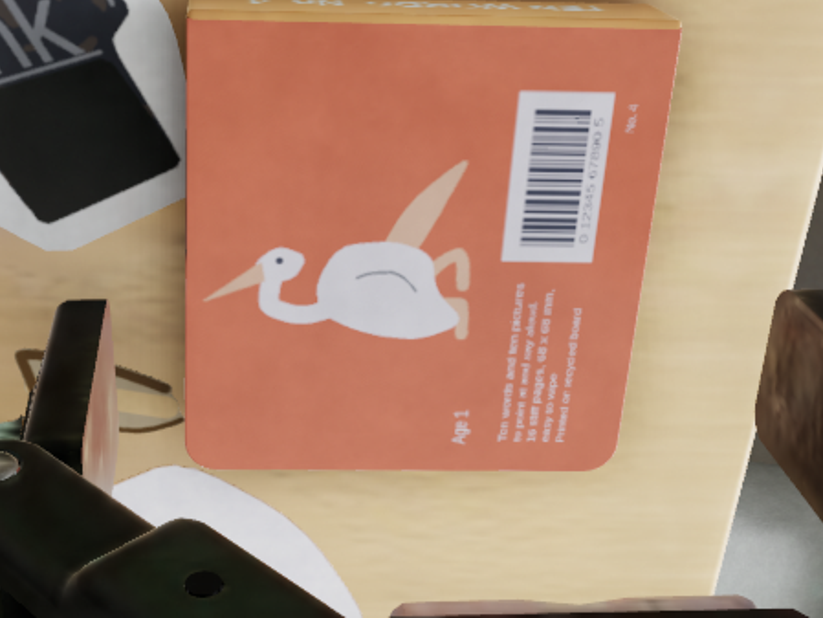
the small red board book broader than 40 mm

yes

How much distance separates the camera from the small red board book?

187 mm

